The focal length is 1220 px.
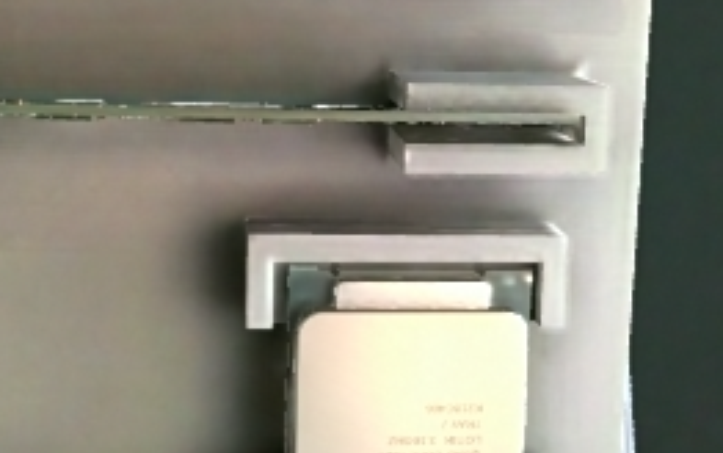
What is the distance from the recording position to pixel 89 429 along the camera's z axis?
0.236 m

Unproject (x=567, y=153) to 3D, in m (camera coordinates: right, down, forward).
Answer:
(0.035, -0.013, 0.209)

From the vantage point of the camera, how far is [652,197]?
1.119 meters

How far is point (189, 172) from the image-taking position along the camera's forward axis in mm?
227

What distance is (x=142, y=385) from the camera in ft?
0.772

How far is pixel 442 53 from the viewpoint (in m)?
0.228

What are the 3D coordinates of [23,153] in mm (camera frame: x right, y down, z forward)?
(-62, -14, 224)

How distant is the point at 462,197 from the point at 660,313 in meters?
0.949

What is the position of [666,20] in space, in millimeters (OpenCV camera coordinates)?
(272, -184, 1085)

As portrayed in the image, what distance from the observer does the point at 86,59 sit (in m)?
0.221

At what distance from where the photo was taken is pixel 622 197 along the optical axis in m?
0.237

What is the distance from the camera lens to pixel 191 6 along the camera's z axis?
22.1 centimetres

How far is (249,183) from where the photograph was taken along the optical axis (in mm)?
229

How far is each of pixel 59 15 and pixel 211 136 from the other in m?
0.035
